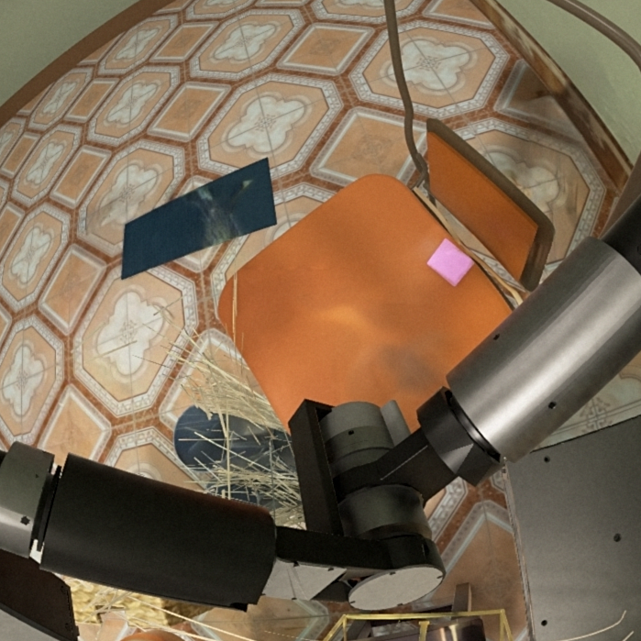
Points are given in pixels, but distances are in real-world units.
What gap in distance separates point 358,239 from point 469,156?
8.31 inches

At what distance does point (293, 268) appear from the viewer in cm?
68.3

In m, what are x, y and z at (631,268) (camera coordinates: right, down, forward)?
(0.151, -0.029, 0.181)

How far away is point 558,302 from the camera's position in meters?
0.20

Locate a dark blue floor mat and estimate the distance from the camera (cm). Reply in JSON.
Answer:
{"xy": [215, 212], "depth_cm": 137.6}

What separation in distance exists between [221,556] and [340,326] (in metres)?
0.48

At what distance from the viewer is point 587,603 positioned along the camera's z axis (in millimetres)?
464

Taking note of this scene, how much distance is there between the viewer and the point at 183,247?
4.506 ft

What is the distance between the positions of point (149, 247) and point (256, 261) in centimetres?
87.2

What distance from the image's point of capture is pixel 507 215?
1.691 feet

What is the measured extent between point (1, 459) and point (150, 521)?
66mm

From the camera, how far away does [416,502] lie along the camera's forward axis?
24.5cm

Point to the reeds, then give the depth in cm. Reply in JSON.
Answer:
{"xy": [279, 521], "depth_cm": 73.9}

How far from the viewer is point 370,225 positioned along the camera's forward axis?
0.66m

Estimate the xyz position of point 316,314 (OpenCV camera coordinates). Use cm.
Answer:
(-0.5, -0.8, 64.6)

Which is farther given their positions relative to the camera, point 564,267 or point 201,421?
point 201,421

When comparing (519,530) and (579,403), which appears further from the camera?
(519,530)

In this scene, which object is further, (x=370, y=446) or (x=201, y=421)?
(x=201, y=421)

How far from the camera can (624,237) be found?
0.643 ft
